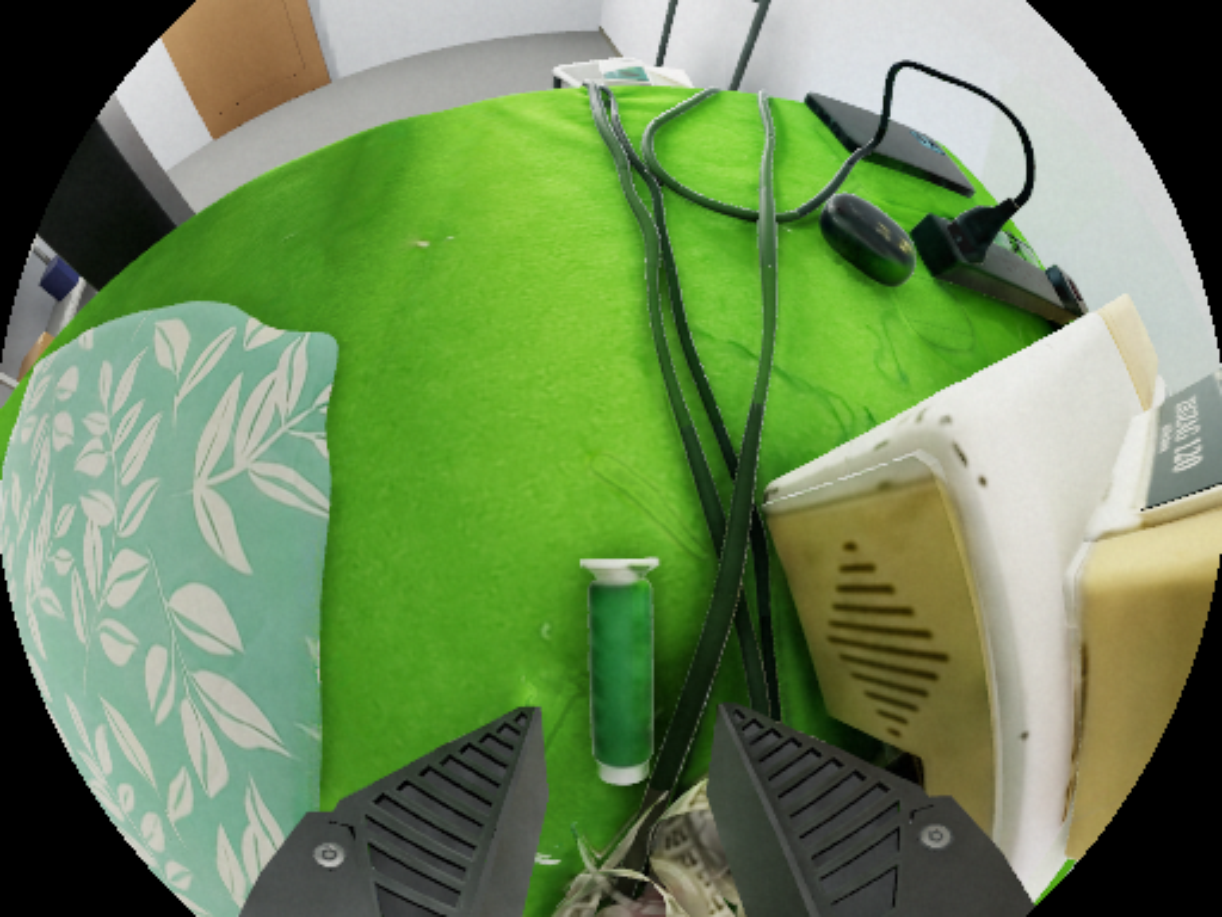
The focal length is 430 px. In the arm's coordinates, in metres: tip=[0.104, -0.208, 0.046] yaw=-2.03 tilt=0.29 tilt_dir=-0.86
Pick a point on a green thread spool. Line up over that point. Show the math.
Green thread spool: pixel (619, 686)
Going straight down, the gripper lands at: (616, 724)
Offset right in the picture ≈ 0.000 m
Offset up in the picture ≈ 0.011 m
Picture right, in the arm's axes = (cos(yaw), sin(yaw)) = (cos(-2.03), sin(-2.03)) = (-0.443, -0.896)
Picture up, in the arm's axes = (-sin(yaw), cos(yaw)) = (0.896, -0.443)
Move = offset right × picture right + offset up × picture up = 0.000 × (-0.443, -0.896) + 0.011 × (0.896, -0.443) = (0.010, -0.005) m
Goal = tip + move = (0.104, -0.208) + (0.010, -0.005) = (0.114, -0.213) m
Distance to move = √(0.010² + (-0.005)²) = 0.011 m
Lined up before the move (within 0.02 m)? 0.011 < 0.02, so yes
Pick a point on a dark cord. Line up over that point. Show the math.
Dark cord: pixel (731, 569)
Going straight down, the gripper lands at: (616, 724)
Offset right in the picture ≈ 0.033 m
Offset up in the picture ≈ 0.042 m
Picture right, in the arm's axes = (cos(yaw), sin(yaw)) = (cos(-2.03), sin(-2.03)) = (-0.443, -0.896)
Picture up, in the arm's axes = (-sin(yaw), cos(yaw)) = (0.896, -0.443)
Move = offset right × picture right + offset up × picture up = 0.033 × (-0.443, -0.896) + 0.042 × (0.896, -0.443) = (0.023, -0.048) m
Goal = tip + move = (0.104, -0.208) + (0.023, -0.048) = (0.127, -0.256) m
Distance to move = √(0.023² + (-0.048)²) = 0.053 m
Lined up before the move (within 0.02 m)? 0.053 ≥ 0.02, so no
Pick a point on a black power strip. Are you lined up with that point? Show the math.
Black power strip: pixel (1053, 285)
Going straight down, the gripper lands at: (616, 724)
Offset right in the picture ≈ 0.370 m
Offset up in the picture ≈ 0.232 m
Picture right, in the arm's axes = (cos(yaw), sin(yaw)) = (cos(-2.03), sin(-2.03)) = (-0.443, -0.896)
Picture up, in the arm's axes = (-sin(yaw), cos(yaw)) = (0.896, -0.443)
Move = offset right × picture right + offset up × picture up = 0.370 × (-0.443, -0.896) + 0.232 × (0.896, -0.443) = (0.044, -0.434) m
Goal = tip + move = (0.104, -0.208) + (0.044, -0.434) = (0.148, -0.642) m
Distance to move = √(0.044² + (-0.434)²) = 0.436 m
Lined up (within 0.02 m)? 0.436 ≥ 0.02, so no
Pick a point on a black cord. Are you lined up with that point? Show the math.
Black cord: pixel (676, 294)
Going straight down, the gripper lands at: (616, 724)
Offset right in the picture ≈ 0.024 m
Offset up in the picture ≈ 0.140 m
Picture right, in the arm's axes = (cos(yaw), sin(yaw)) = (cos(-2.03), sin(-2.03)) = (-0.443, -0.896)
Picture up, in the arm's axes = (-sin(yaw), cos(yaw)) = (0.896, -0.443)
Move = offset right × picture right + offset up × picture up = 0.024 × (-0.443, -0.896) + 0.140 × (0.896, -0.443) = (0.115, -0.084) m
Goal = tip + move = (0.104, -0.208) + (0.115, -0.084) = (0.219, -0.292) m
Distance to move = √(0.115² + (-0.084)²) = 0.142 m
Lined up (within 0.02 m)? 0.142 ≥ 0.02, so no
